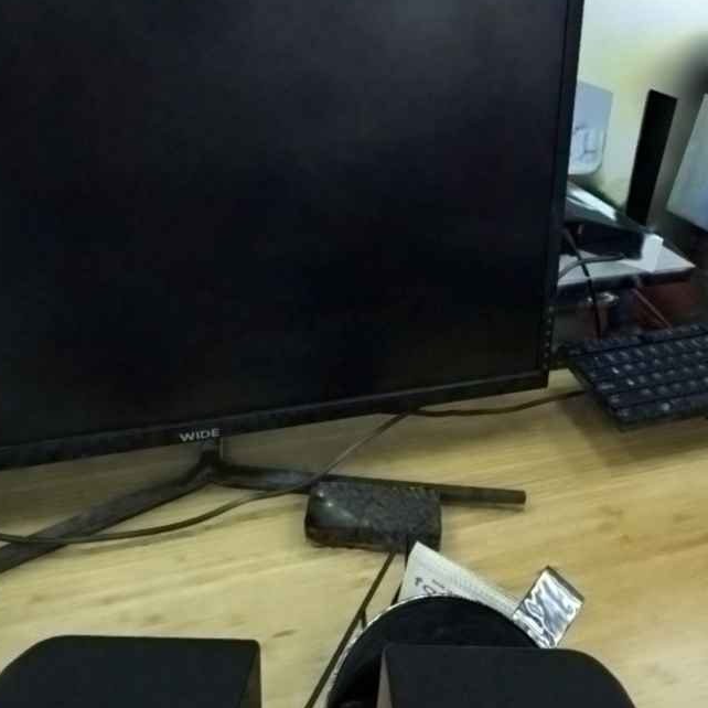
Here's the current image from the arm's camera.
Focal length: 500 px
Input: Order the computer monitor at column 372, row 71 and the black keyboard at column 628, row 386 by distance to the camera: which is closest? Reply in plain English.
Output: The nearer one is the computer monitor.
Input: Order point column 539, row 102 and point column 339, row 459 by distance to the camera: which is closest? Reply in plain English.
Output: The nearer one is point column 539, row 102.
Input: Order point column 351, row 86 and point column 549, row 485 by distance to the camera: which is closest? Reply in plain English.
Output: The nearer one is point column 351, row 86.
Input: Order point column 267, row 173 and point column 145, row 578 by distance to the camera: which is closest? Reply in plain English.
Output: The nearer one is point column 267, row 173.
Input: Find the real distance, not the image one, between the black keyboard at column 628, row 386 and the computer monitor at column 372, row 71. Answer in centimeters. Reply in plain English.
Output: Around 41.4 cm, point to point.
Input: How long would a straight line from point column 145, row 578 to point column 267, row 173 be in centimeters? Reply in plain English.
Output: Roughly 35.9 cm.
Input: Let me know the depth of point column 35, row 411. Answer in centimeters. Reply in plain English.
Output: I'd estimate 45.2 cm.
